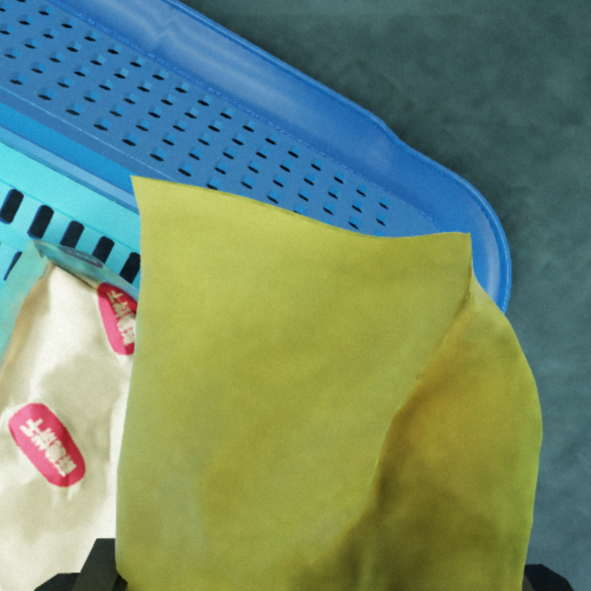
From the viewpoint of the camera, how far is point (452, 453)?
0.104 metres

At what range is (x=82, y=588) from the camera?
0.135 m

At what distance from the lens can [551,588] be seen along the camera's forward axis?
0.143m

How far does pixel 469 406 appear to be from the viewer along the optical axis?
10.5 centimetres

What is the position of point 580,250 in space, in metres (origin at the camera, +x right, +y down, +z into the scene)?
(0.089, -0.014, 0.360)

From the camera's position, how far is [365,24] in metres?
0.349

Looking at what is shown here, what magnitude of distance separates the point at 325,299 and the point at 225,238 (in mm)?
19

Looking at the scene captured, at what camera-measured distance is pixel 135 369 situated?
144mm

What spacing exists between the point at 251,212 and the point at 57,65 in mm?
172

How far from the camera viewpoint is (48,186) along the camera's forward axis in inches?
9.97

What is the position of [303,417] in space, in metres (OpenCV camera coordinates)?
(0.001, 0.013, 0.116)

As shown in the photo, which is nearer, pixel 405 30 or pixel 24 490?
pixel 24 490

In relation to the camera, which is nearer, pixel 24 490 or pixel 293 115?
pixel 24 490

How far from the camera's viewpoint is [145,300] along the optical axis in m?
0.148

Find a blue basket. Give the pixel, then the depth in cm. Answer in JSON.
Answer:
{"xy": [51, 146], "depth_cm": 25.3}

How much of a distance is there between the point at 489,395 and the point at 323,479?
17 mm

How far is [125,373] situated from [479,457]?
13.3 centimetres
